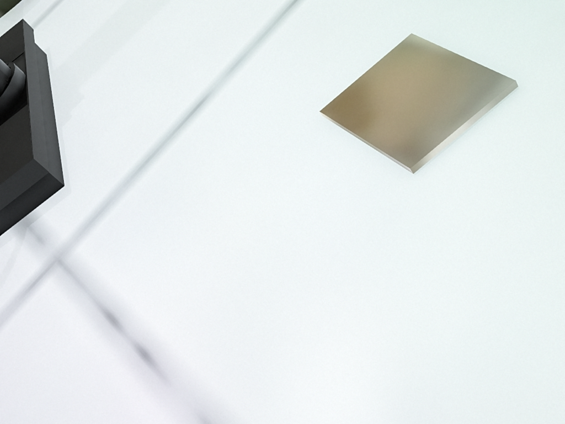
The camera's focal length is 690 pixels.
Depth to the small tan board near (401, 92), please. Give it in centimeters. about 25.7 centimeters
Depth to the surface at (24, 47), please. Give it in centimeters. about 45.6 centimeters
Depth to the surface at (419, 43), please. Give it in centimeters. about 26.9 centimeters
Depth to the surface at (395, 100), please. Give it in centimeters. about 25.6 centimeters
